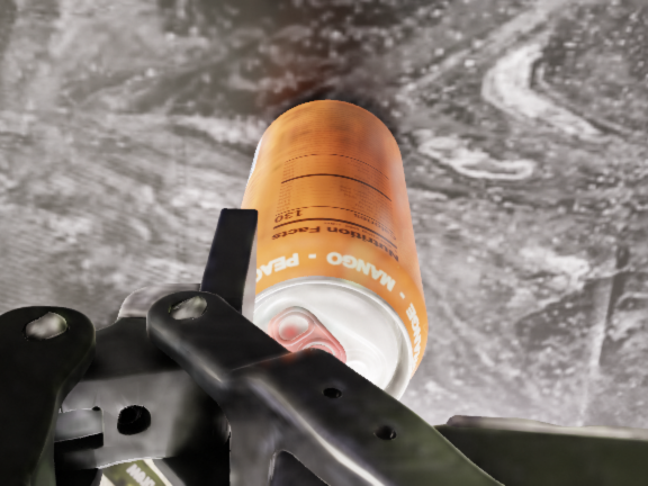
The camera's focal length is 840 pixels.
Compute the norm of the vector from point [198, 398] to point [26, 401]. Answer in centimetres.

2.8 centimetres

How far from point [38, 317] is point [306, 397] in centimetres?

4.2 centimetres

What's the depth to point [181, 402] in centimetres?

12.0 centimetres

